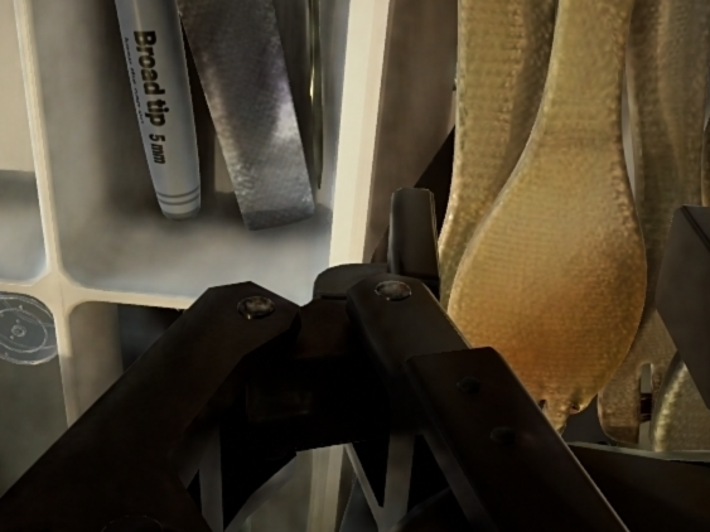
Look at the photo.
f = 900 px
The wooden spork at (558, 310) from the marker pen at (139, 6), distance?
A. 219 mm
B. 76 mm
C. 154 mm
D. 108 mm
-> C. 154 mm
How far away from the viewer does the knife at (222, 25) sit?
A. 562 mm
B. 273 mm
-> B. 273 mm
What distance separates the marker pen at (139, 6) from the camera?
A. 126 mm
B. 58 mm
C. 271 mm
-> C. 271 mm
